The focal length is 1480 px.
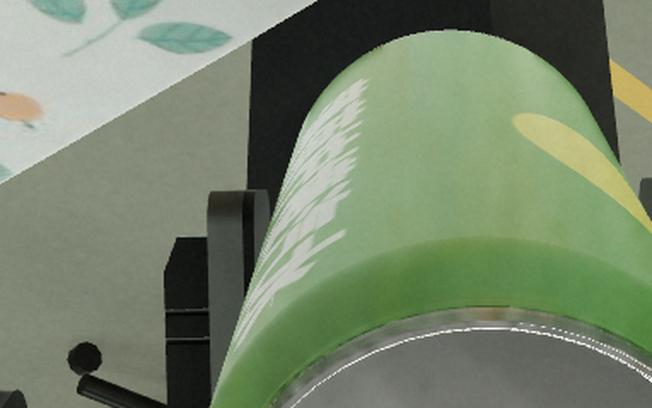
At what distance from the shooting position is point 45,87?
60.2 centimetres

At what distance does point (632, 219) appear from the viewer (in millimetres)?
168

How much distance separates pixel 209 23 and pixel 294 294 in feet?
1.406

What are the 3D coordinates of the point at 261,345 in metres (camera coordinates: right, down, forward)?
(-0.006, 0.013, 0.141)

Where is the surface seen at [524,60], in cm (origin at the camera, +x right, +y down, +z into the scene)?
(3.3, -2.4, 24.4)

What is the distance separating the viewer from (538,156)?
0.573 ft

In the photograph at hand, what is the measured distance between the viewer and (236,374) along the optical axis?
142 mm

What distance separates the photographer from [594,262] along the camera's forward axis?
0.454 feet

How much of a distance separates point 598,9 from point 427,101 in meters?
0.639

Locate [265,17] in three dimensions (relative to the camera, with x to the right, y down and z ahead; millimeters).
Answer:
(-23, -70, 561)

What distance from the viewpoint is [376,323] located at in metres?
0.134

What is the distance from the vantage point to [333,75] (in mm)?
729

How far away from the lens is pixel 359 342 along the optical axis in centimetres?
13.2

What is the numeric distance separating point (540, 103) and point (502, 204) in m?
0.062

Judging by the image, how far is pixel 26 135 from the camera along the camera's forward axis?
63.7cm
